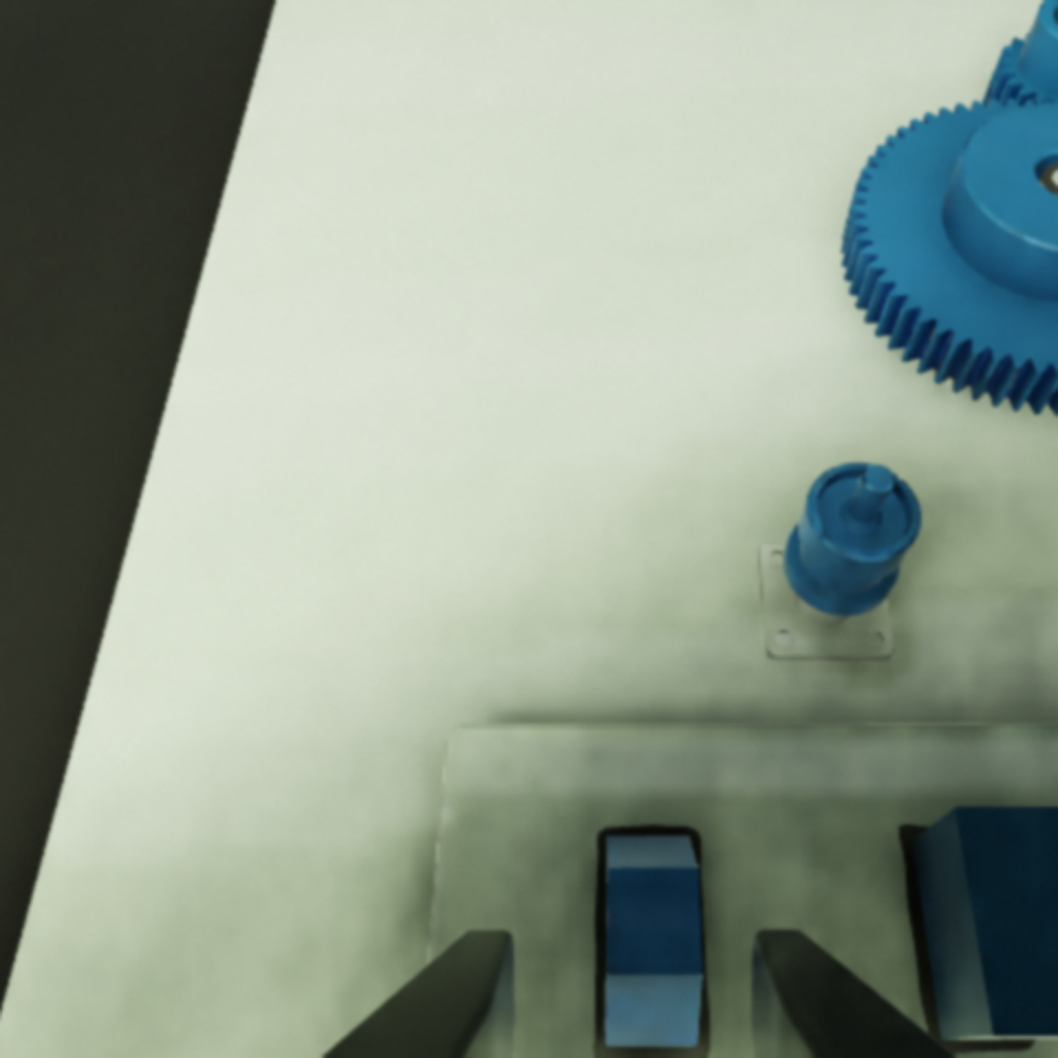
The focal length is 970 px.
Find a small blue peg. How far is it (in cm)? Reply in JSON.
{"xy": [871, 543], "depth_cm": 11.4}
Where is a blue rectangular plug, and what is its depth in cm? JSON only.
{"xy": [1019, 955], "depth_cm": 9.2}
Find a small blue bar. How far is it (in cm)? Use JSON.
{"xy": [653, 867], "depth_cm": 9.7}
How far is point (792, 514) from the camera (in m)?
0.145
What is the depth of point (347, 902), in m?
0.119
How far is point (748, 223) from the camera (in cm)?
17.3
